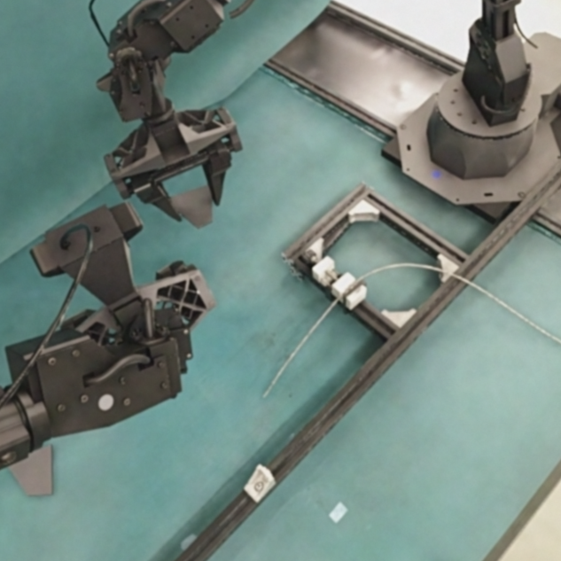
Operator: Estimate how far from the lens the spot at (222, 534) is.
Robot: 0.537 meters
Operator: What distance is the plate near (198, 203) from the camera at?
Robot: 0.696 meters
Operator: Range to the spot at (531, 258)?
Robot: 0.696 meters
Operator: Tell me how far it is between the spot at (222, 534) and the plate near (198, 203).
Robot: 0.389 meters
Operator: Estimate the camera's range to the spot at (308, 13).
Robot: 0.940 meters
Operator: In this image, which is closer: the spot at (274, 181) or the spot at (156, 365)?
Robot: the spot at (156, 365)
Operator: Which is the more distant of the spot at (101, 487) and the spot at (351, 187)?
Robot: the spot at (351, 187)
